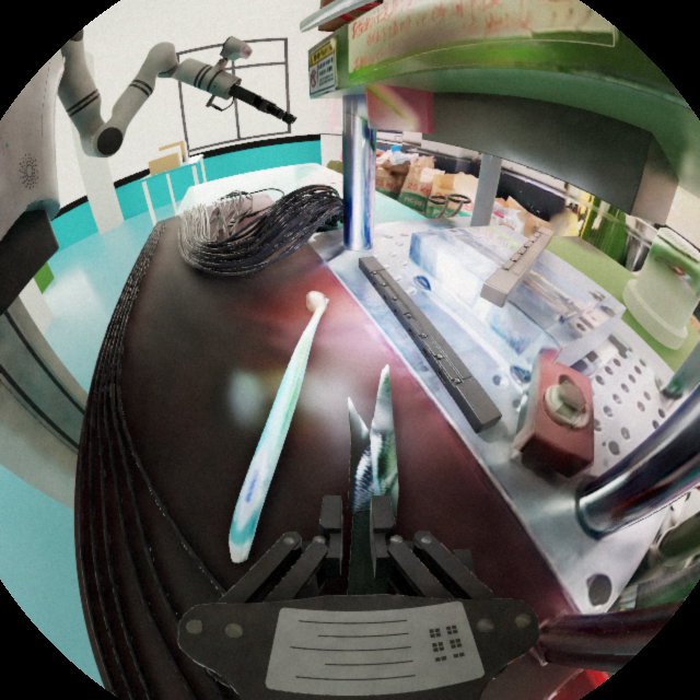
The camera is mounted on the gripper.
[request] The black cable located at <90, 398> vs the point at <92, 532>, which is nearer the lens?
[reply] the point at <92, 532>
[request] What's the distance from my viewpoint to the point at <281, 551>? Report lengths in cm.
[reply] 7.5cm
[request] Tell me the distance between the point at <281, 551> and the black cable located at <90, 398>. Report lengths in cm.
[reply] 20.9cm
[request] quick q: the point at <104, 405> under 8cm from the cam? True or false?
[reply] false
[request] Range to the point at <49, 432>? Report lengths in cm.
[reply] 26.0cm
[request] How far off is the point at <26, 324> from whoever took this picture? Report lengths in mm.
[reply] 248mm
